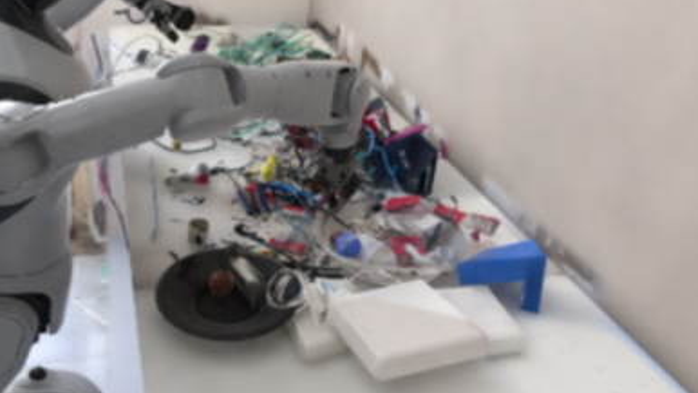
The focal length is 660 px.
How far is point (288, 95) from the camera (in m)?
1.02
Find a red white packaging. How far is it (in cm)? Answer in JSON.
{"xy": [415, 245], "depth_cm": 123.7}
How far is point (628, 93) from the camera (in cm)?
108.5
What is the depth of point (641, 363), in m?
1.06
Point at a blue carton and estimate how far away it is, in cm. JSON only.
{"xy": [518, 258], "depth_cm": 112.9}
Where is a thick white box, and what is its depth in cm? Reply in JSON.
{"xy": [393, 339], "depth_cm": 96.4}
